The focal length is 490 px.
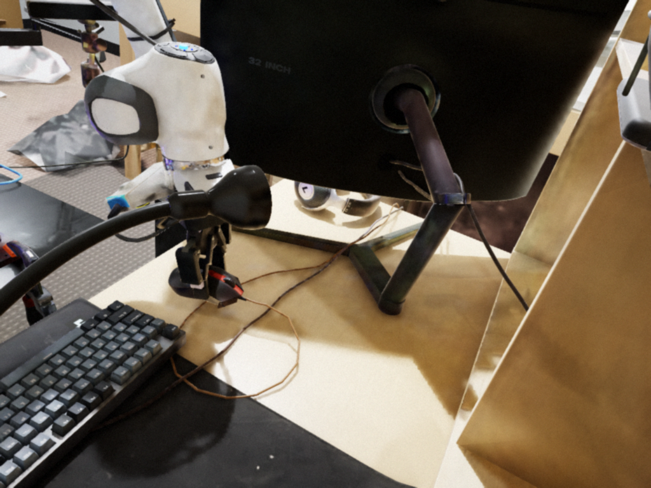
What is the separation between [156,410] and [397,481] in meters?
0.316

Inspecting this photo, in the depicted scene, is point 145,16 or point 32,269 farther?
point 145,16

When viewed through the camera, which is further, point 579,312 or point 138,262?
point 138,262

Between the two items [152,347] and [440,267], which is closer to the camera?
[152,347]

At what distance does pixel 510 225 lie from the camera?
6.972 ft

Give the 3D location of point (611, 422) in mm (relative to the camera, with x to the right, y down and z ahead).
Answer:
(315, 197, 534)

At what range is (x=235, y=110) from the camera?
89.4 cm

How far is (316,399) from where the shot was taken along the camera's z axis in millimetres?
689

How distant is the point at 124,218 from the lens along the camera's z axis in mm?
211

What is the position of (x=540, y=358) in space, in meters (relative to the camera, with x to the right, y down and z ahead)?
(0.239, 0.127, 0.540)

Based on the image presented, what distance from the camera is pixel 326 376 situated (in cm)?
72.7

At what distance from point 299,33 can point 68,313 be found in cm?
56.4

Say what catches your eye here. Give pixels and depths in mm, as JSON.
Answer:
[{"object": "black gooseneck desk lamp", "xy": [234, 193], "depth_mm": 233}, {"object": "keyboard cable", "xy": [245, 327], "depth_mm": 772}, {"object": "power cable", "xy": [492, 255], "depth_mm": 673}]

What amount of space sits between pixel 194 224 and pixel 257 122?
30.4cm

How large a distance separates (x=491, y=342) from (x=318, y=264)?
34.8cm

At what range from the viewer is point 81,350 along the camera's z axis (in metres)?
0.647

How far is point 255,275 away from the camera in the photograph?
0.895m

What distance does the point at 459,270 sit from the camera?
1.039 meters
